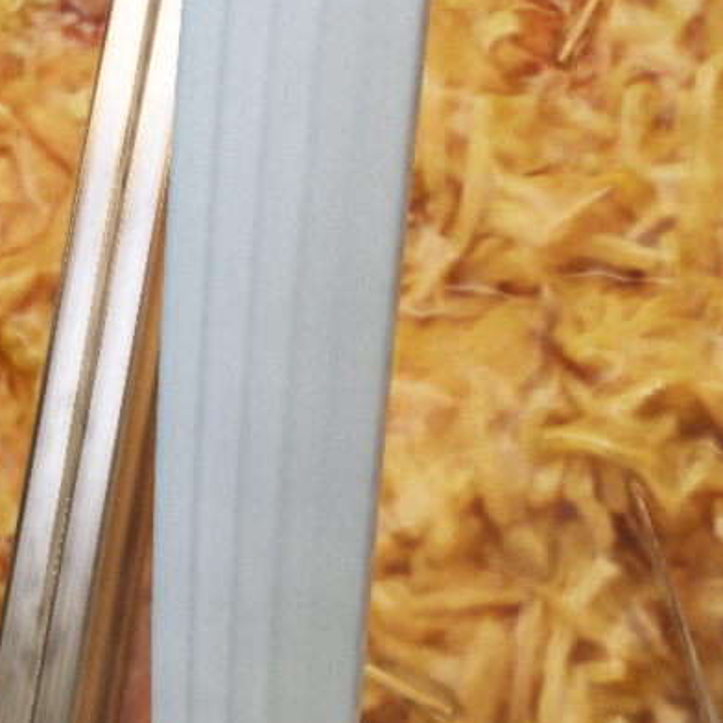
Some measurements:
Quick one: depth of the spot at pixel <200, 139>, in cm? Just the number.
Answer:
18.5
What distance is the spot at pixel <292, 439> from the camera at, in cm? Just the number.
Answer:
19.5
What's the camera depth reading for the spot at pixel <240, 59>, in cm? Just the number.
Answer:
18.2
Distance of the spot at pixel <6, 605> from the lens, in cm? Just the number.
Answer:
51.6
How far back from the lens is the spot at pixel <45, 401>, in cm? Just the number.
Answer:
52.7
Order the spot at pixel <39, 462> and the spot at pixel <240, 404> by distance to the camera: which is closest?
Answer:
spot at pixel <240, 404>
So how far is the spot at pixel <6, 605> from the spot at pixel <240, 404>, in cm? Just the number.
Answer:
34.6
